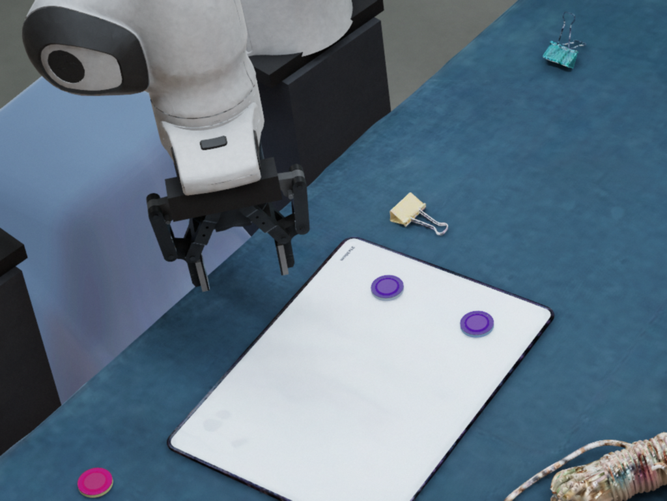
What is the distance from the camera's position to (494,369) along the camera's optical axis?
179.5cm

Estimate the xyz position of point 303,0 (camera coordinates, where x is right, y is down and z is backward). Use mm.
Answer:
(-32, -260, -2111)

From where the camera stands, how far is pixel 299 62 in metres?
2.14

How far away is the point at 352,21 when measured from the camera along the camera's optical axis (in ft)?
7.13

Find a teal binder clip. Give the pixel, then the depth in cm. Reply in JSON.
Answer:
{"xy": [558, 51], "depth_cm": 209.5}

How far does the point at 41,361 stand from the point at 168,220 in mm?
384

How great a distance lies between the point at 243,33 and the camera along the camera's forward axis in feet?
5.26

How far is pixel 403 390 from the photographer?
1788 mm

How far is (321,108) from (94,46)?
0.64 metres

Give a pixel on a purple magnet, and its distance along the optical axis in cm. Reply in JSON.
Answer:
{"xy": [481, 327], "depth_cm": 182.5}

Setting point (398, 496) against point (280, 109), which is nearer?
point (398, 496)

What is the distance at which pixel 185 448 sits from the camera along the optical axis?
1766mm

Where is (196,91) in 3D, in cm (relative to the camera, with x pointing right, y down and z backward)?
(-10.8, -12.6, -160.2)

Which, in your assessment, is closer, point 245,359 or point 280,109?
point 245,359

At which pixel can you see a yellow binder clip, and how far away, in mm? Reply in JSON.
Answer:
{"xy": [401, 214], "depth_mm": 1946}

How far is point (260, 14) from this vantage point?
2.11 m

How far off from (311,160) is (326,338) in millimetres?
412

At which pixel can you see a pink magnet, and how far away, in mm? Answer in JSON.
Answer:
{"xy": [96, 479], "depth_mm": 1747}

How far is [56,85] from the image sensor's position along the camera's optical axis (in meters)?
1.62

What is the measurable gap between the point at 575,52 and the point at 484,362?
430 mm

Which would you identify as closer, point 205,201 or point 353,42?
point 205,201

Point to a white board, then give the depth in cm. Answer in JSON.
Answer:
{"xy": [311, 413], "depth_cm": 177.9}
